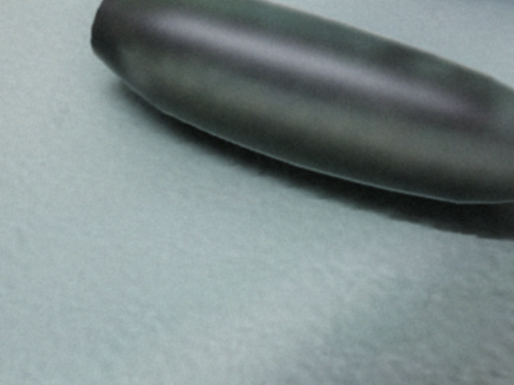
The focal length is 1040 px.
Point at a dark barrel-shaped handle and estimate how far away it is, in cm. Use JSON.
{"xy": [204, 32], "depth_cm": 21.3}
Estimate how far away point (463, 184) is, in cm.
19.8
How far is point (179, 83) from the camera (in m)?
0.22
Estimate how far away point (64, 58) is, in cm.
25.1
